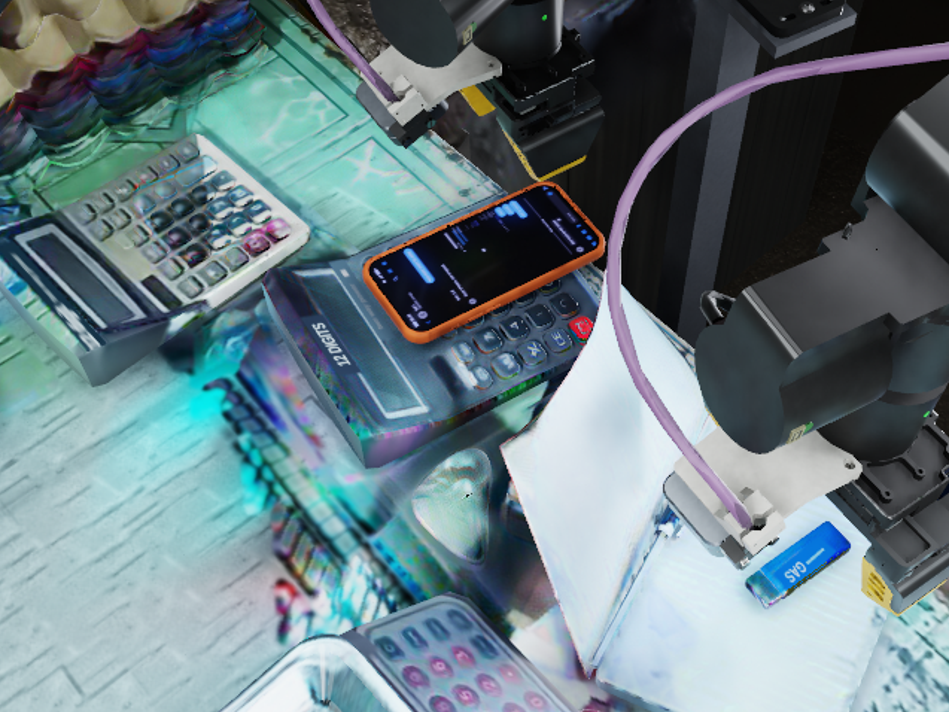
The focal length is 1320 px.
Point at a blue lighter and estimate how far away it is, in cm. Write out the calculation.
Pixel: (826, 535)
Opposite edges: (753, 596), (841, 533)
Size in pixels = sqrt((841 - 753)^2 + (596 - 533)^2) = 108 px
True size: about 6.7 cm
Distance from the camera = focal length * true size / size in pixels = 1320 * 6.7 / 108 = 81.9 cm
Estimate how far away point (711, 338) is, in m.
0.539
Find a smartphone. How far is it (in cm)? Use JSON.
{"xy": [423, 310], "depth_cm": 87.1}
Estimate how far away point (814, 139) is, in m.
1.777
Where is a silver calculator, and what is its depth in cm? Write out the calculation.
Pixel: (201, 207)
Opposite edges: (25, 320), (241, 168)
Size in pixels = sqrt((241 - 25)^2 + (320 - 168)^2) = 264 px
True size: about 19.2 cm
Distance from the camera = focal length * true size / size in pixels = 1320 * 19.2 / 264 = 96.0 cm
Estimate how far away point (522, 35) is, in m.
0.760
